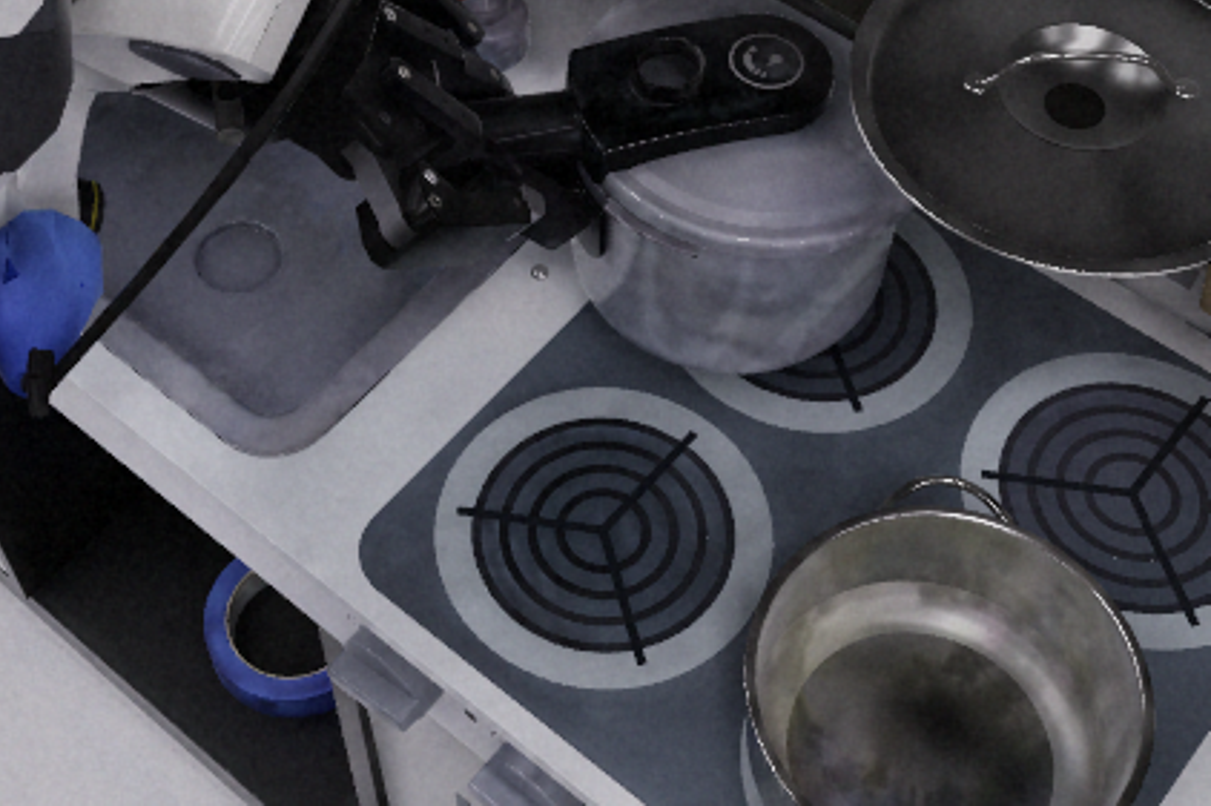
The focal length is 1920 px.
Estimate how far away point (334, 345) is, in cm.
80.4
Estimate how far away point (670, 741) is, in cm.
62.4
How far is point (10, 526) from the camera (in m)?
1.091
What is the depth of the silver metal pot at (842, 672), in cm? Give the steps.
True size ≈ 11.8 cm
Edges: (746, 639), (1135, 639)
Size in pixels = 1135 − 746 = 389 px
Distance from the camera = focal length × true size / size in pixels = 1920 × 11.8 / 389 = 58.2 cm
